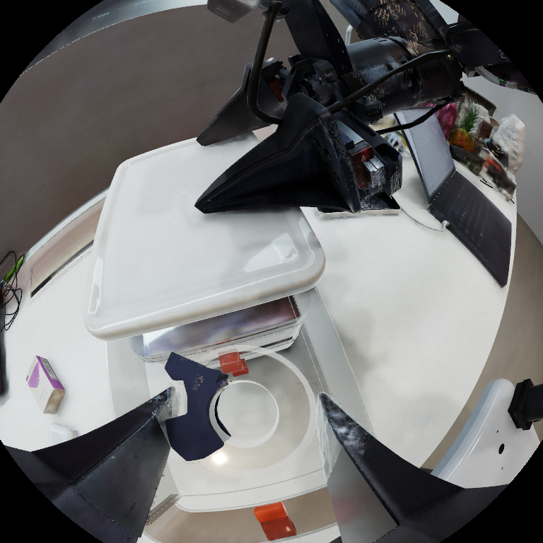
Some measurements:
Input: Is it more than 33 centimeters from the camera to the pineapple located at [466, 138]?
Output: Yes.
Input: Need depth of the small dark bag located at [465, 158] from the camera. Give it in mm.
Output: 480 millimeters.
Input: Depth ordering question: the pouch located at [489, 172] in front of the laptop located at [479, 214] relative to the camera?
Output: No.
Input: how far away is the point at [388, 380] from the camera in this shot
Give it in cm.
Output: 21.0 centimeters.
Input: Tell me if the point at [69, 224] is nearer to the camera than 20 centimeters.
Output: No.
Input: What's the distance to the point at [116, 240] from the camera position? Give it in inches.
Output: 4.5 inches.
